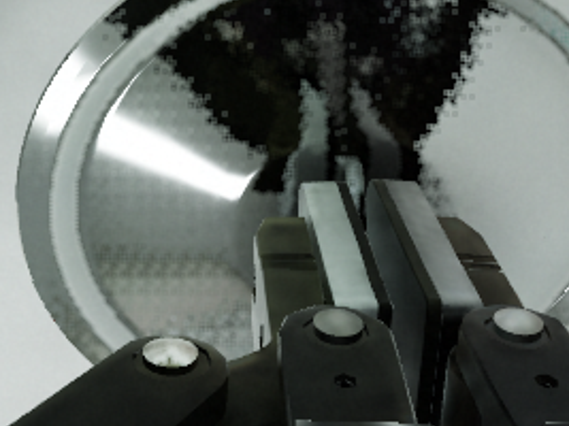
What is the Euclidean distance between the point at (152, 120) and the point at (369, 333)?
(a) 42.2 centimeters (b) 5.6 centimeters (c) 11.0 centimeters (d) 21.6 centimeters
b

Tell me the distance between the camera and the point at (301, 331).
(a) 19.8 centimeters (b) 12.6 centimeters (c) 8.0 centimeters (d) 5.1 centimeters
b

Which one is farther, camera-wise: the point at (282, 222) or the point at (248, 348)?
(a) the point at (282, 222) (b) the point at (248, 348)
b

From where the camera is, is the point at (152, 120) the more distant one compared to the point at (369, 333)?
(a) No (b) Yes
b

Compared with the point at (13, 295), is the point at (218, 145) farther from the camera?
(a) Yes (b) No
b

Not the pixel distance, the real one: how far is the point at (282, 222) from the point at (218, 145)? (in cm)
1.6 centimeters.

